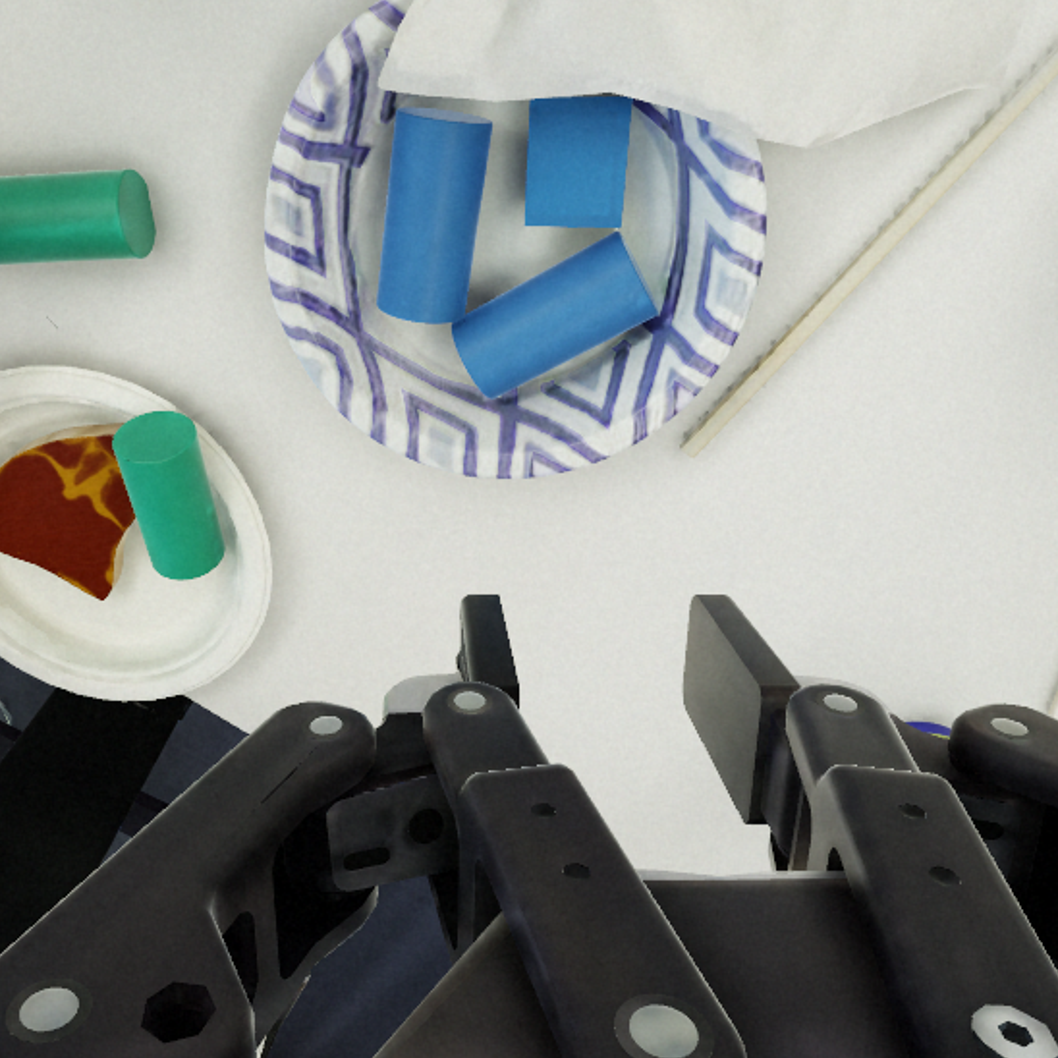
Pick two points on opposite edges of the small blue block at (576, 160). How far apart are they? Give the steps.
Real span ≈ 2.9 cm
Edges: (527, 159), (627, 163)
Span in pixels = √((627 - 527)² + (163 - 159)²) = 100 px
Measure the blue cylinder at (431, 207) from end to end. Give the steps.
Real span ≈ 6.3 cm
Edges: (415, 322), (445, 110)
Span in pixels = √((445 - 415)² + (322 - 110)²) = 214 px
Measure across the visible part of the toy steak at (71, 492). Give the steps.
Real span ≈ 5.3 cm
Edges: (6, 461), (133, 522)
Span in pixels = √((133 - 6)² + (522 - 461)²) = 141 px
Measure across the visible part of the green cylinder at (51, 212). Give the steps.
Real span ≈ 2.8 cm
Edges: (49, 173), (54, 262)
Span in pixels = √((54 - 49)² + (262 - 173)²) = 89 px
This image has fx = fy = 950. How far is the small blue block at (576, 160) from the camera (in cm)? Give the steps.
Depth = focal length · real span / span in pixels = 950 · 2.9 / 100 = 27.6 cm
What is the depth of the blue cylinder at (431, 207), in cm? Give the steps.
Depth = focal length · real span / span in pixels = 950 · 6.3 / 214 = 28.0 cm
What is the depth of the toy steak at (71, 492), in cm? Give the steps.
Depth = focal length · real span / span in pixels = 950 · 5.3 / 141 = 35.7 cm
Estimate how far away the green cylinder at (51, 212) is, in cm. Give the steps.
Depth = focal length · real span / span in pixels = 950 · 2.8 / 89 = 29.9 cm
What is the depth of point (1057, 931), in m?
0.114
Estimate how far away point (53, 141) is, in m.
0.323
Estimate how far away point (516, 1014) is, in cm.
7.8
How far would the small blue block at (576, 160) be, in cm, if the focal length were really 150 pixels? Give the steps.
Depth = focal length · real span / span in pixels = 150 · 2.9 / 100 = 4.3 cm
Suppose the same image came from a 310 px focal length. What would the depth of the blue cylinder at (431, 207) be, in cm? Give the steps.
Depth = focal length · real span / span in pixels = 310 · 6.3 / 214 = 9.1 cm
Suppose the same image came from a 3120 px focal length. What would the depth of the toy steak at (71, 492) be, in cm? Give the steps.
Depth = focal length · real span / span in pixels = 3120 · 5.3 / 141 = 117.3 cm
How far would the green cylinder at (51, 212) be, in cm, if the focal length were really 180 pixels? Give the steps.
Depth = focal length · real span / span in pixels = 180 · 2.8 / 89 = 5.7 cm
